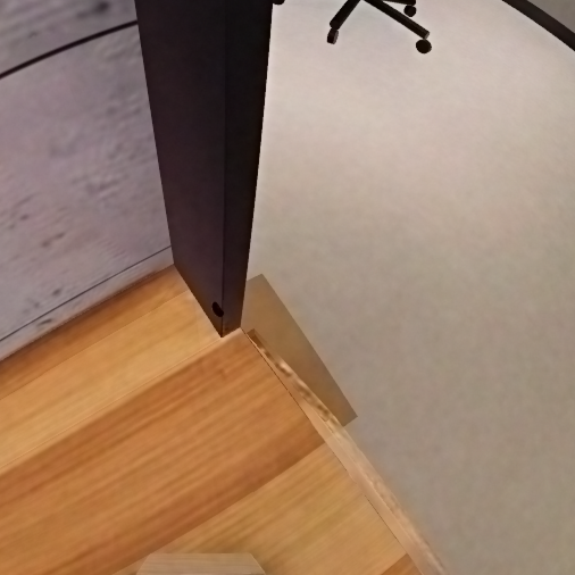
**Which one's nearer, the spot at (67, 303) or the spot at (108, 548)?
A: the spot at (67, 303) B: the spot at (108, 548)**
B

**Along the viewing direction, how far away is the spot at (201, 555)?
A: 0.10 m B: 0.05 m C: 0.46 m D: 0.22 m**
A

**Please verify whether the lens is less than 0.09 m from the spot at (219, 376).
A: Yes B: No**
B

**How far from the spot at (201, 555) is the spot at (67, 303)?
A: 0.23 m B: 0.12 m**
B

